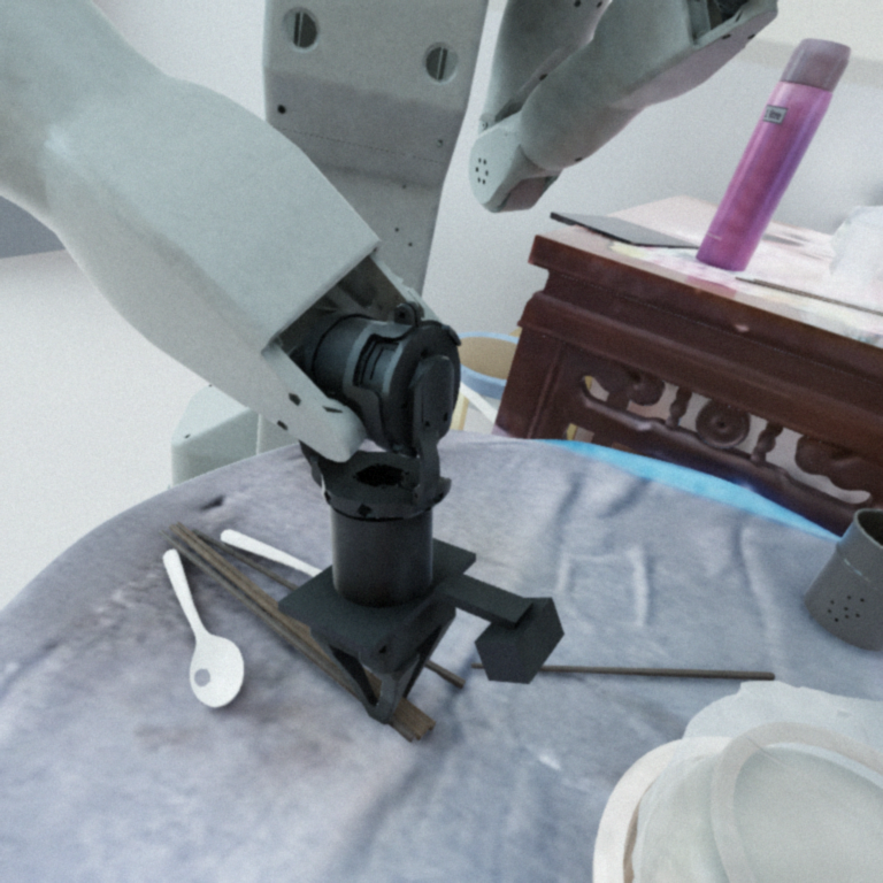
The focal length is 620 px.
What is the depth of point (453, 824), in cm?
34.7
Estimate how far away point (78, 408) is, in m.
1.633
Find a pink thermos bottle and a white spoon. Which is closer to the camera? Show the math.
Pink thermos bottle: pixel (782, 137), depth ≈ 74.5 cm
White spoon: pixel (255, 549), depth ≈ 48.6 cm
Compare the depths: 48.6 < 74.5
Closer: white spoon
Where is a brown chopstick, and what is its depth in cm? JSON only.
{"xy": [301, 635], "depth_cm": 42.2}
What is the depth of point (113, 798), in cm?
32.4
